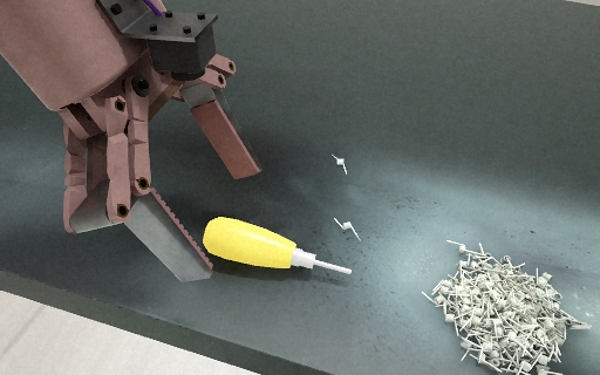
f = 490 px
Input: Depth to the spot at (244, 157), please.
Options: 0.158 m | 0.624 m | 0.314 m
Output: 0.314 m
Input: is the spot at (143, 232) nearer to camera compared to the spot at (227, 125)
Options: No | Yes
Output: Yes
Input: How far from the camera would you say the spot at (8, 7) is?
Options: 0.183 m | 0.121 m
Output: 0.183 m
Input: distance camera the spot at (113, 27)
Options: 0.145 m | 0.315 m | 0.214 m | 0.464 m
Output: 0.214 m
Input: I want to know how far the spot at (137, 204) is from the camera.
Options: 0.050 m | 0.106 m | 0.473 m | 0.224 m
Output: 0.224 m
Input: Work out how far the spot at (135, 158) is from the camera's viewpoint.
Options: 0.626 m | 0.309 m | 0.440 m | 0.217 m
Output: 0.217 m
